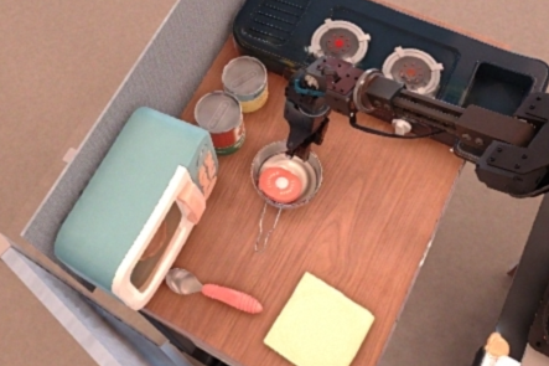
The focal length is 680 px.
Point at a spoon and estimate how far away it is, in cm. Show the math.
Position in the image: (232, 298)
Opposite edges: (166, 275), (260, 312)
Apparent size = sqrt((260 - 166)^2 + (312 - 275)^2) = 101 px
True size: about 13.5 cm
Distance from the camera = focal length * true size / apparent size = 680 * 13.5 / 101 = 90.9 cm
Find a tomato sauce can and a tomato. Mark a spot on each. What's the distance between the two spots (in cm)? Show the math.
Tomato sauce can: at (213, 107), depth: about 95.5 cm
Tomato: at (270, 184), depth: about 93.6 cm
Difference in the image plane: about 13.2 cm
Depth difference = 95.5 - 93.6 = 1.9 cm
Distance = sqrt(difference in the image plane^2 + depth difference^2) = sqrt(13.2^2 + 1.9^2) = 13.3 cm
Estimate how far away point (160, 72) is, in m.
0.93
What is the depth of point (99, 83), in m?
1.93
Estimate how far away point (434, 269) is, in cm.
158.2
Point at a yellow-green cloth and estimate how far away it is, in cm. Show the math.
Position in the image: (310, 316)
Opposite edges: (284, 307), (356, 353)
Apparent size = sqrt((356 - 284)^2 + (353 - 307)^2) = 85 px
True size: about 10.4 cm
Distance from the camera = focal length * true size / apparent size = 680 * 10.4 / 85 = 83.2 cm
